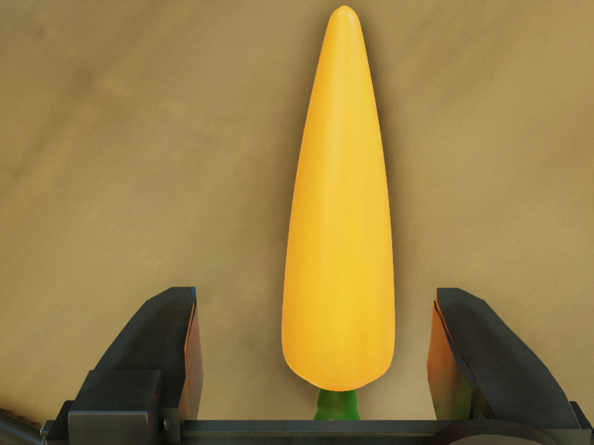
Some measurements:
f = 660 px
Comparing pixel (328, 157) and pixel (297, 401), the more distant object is pixel (297, 401).
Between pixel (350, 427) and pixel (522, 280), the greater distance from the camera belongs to pixel (522, 280).
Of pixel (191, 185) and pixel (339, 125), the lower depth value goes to pixel (339, 125).
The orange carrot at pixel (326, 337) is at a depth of 6.5 in.
